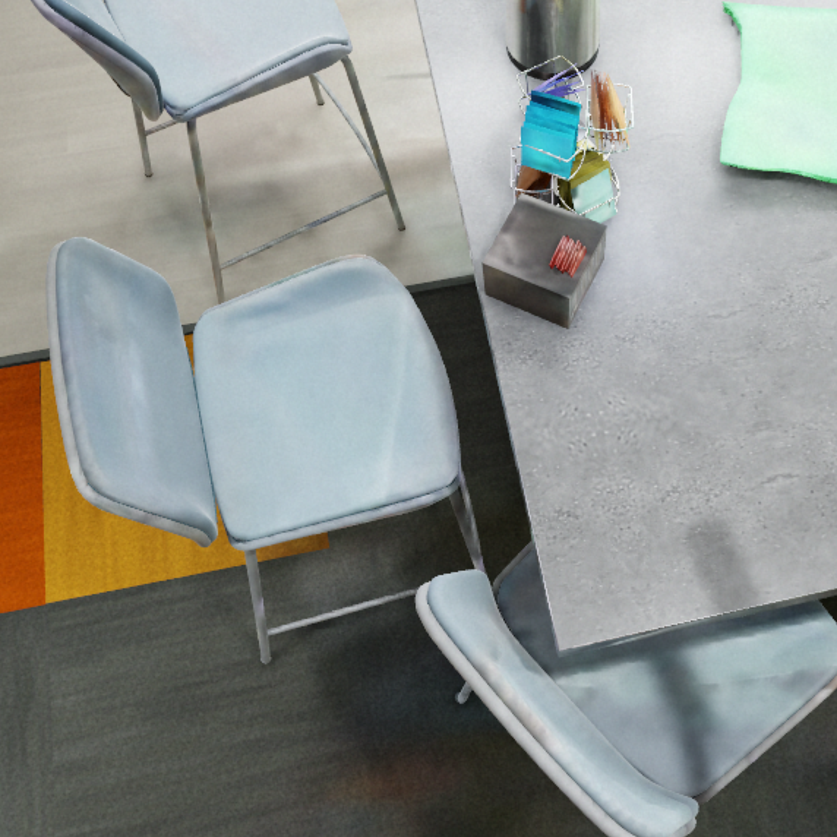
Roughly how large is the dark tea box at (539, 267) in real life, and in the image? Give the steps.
Real size ≈ 14.8 cm
Opposite edges: (522, 310), (564, 209)
Size in pixels = sqrt((564 - 522)^2 + (310 - 209)^2) = 109 px
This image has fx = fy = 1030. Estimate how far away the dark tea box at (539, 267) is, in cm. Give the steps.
Depth = focal length * real size / size in pixels = 1030 * 14.8 / 109 = 139.9 cm
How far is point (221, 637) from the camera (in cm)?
221.2
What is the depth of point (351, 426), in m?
1.76
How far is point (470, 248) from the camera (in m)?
1.47
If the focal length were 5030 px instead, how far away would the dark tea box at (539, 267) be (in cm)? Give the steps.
Depth = focal length * real size / size in pixels = 5030 * 14.8 / 109 = 683.0 cm
